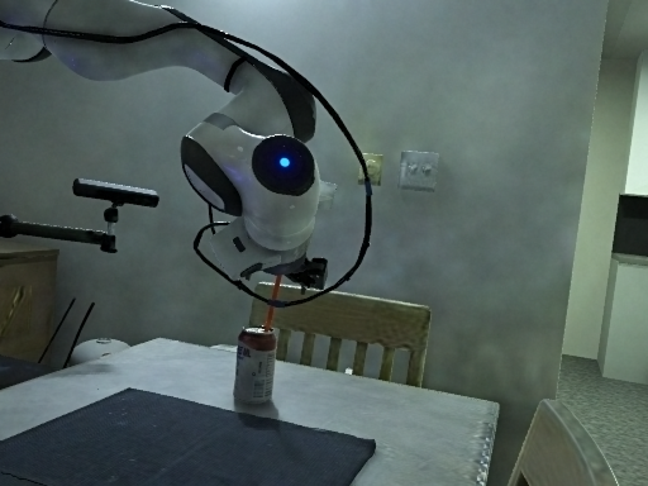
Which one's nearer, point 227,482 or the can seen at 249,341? point 227,482
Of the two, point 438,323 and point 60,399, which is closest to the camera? point 60,399
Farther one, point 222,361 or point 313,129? point 222,361
